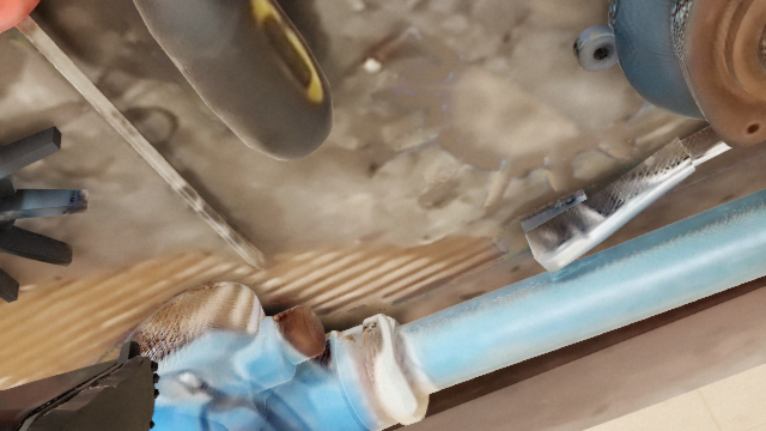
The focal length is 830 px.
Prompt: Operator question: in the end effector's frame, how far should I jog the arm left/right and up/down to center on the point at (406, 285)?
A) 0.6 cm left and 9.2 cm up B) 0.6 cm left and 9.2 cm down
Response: B

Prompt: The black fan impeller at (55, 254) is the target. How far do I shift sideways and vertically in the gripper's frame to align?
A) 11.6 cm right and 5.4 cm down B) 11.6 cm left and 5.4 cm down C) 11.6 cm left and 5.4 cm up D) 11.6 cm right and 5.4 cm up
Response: B

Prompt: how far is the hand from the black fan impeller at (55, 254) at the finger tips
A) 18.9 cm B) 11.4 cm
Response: A

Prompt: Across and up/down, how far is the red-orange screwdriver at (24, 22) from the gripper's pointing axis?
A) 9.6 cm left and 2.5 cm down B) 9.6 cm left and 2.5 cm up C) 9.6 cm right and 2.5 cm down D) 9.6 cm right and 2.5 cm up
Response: B

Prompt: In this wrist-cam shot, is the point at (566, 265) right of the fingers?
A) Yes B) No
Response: A

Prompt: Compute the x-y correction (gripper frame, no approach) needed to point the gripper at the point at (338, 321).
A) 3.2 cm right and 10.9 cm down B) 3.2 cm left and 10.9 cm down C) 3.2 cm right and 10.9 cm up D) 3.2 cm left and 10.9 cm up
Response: B

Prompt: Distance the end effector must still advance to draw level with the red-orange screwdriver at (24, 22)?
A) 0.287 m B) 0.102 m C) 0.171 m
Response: B

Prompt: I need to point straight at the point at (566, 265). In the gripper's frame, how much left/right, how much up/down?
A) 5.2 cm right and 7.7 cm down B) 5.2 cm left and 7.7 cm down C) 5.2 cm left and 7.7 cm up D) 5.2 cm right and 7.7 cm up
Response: A

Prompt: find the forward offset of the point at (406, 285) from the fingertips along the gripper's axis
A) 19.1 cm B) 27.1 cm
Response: A

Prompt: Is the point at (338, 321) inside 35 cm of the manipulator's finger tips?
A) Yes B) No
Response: A

